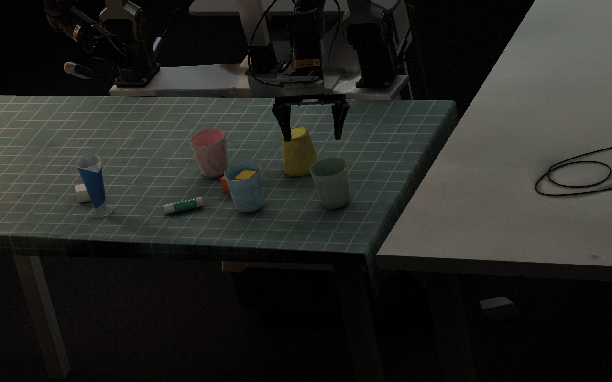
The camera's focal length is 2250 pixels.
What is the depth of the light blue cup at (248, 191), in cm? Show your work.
Actual span ≈ 10.4 cm
Edge pixels: (239, 162), (255, 210)
Span in pixels = sqrt((255 - 239)^2 + (210 - 162)^2) = 51 px
Depth = focal length * actual span / span in pixels = 2250 * 10.4 / 51 = 458.8 cm
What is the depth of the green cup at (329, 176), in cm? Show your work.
Actual span ≈ 10.4 cm
Edge pixels: (328, 158), (331, 208)
Span in pixels = sqrt((331 - 328)^2 + (208 - 158)^2) = 50 px
Depth = focal length * actual span / span in pixels = 2250 * 10.4 / 50 = 468.0 cm
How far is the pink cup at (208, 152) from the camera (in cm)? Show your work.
Actual span ≈ 10.3 cm
Edge pixels: (206, 129), (211, 177)
Span in pixels = sqrt((211 - 206)^2 + (177 - 129)^2) = 48 px
Depth = focal length * actual span / span in pixels = 2250 * 10.3 / 48 = 482.8 cm
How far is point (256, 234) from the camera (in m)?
4.475
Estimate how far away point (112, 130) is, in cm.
498.9
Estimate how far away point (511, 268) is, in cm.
422.7
